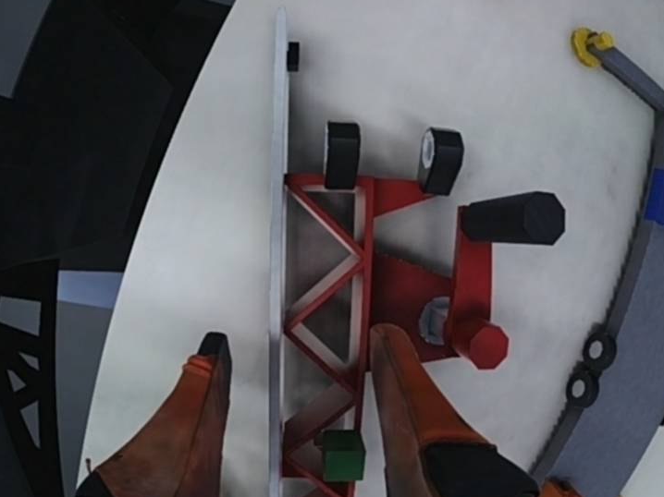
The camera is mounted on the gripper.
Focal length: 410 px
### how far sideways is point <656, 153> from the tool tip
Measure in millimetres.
Estimate: 218 millimetres right.

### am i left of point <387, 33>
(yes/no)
yes

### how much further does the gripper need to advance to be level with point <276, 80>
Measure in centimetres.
It's 5.1 centimetres.

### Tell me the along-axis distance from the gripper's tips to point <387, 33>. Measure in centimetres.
Roughly 10.8 centimetres.

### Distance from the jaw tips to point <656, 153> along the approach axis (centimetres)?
I'd say 8.9 centimetres.

